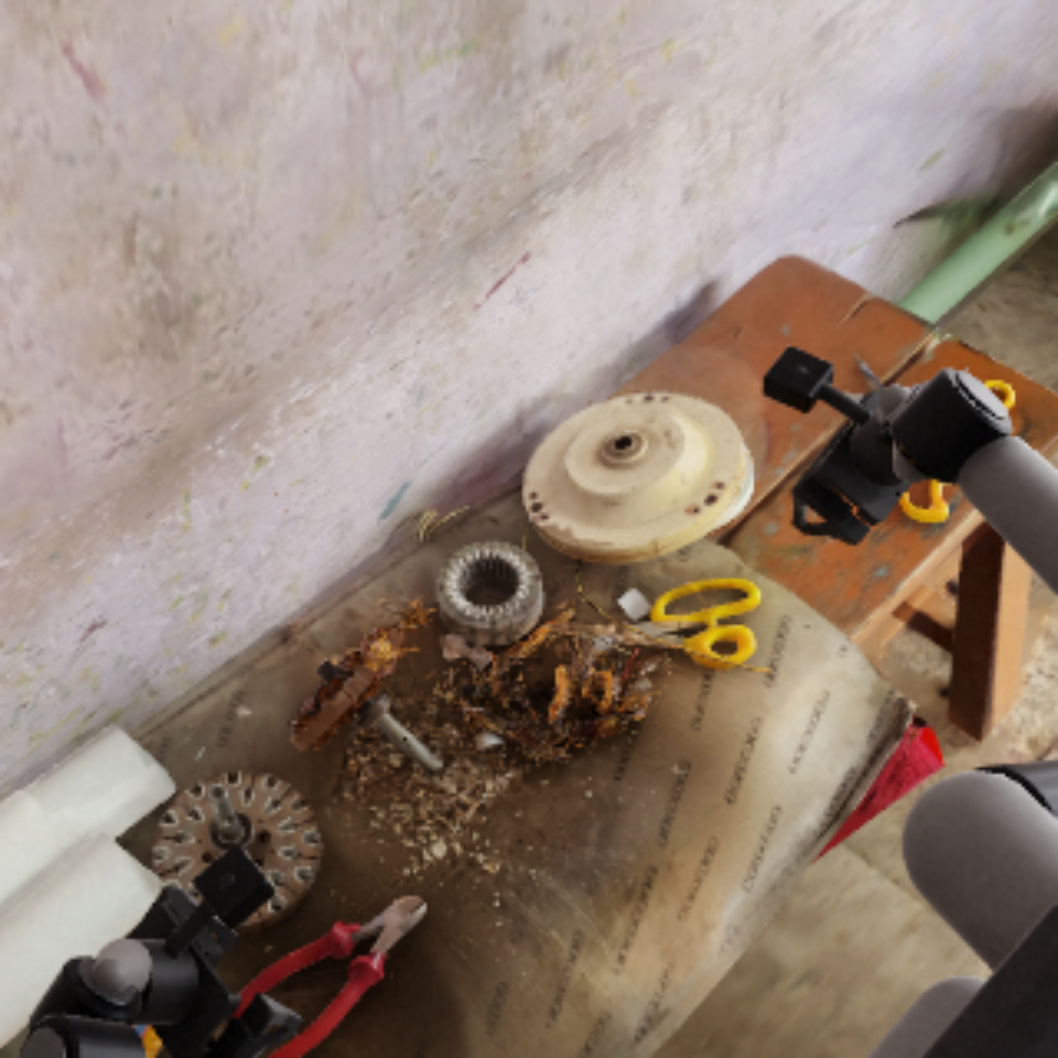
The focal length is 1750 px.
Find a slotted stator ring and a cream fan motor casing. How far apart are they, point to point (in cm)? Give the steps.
Slotted stator ring: pixel (517, 623), depth: about 153.1 cm
Cream fan motor casing: pixel (676, 474), depth: about 153.3 cm
Gap in the image plane: about 19.0 cm
Depth gap = 153.3 - 153.1 = 0.2 cm
Straight-line distance = sqrt(gap in the image plane^2 + depth gap^2) = sqrt(19.0^2 + 0.2^2) = 19.0 cm
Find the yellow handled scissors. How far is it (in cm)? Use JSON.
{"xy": [738, 636], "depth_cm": 151.0}
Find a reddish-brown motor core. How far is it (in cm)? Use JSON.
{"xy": [358, 695], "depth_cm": 141.8}
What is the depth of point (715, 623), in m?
1.527
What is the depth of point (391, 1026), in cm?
134.5
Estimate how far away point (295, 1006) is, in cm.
137.2
